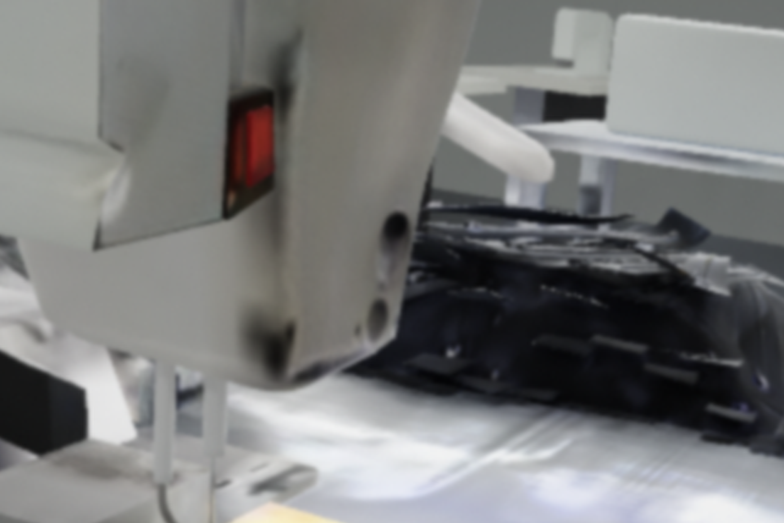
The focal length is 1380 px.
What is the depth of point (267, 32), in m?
0.33
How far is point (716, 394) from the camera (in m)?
0.68
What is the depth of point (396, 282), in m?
0.42
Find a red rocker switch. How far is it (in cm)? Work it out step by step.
Location: (257, 123)
Edge pixels: (261, 107), (261, 178)
Apparent size = 178 - 107 = 71 px
Real size: about 1.7 cm
Distance from the camera = focal length * real size / apparent size = 1380 * 1.7 / 71 = 33.0 cm
